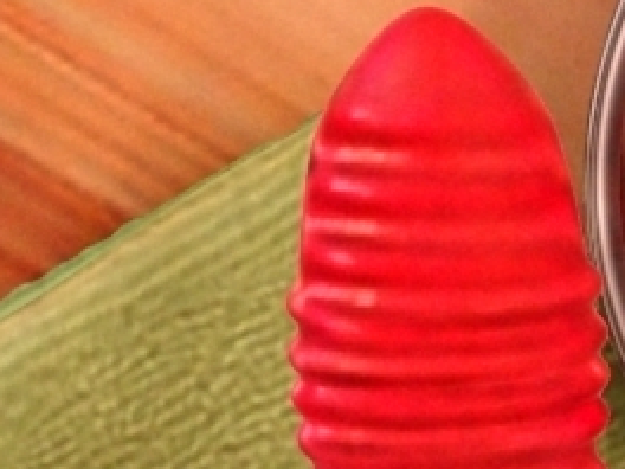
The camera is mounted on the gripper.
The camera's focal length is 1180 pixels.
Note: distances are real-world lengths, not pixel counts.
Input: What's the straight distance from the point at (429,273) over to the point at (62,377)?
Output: 2.8 inches
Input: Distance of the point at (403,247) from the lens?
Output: 3.3 inches
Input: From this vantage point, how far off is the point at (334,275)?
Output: 3.3 inches
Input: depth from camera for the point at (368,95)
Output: 3.3 inches
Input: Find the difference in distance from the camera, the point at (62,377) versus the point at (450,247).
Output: 2.4 inches
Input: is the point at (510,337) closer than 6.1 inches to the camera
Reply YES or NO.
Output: YES
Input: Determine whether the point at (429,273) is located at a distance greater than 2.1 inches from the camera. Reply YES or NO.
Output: YES
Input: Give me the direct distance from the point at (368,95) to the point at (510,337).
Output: 0.8 inches
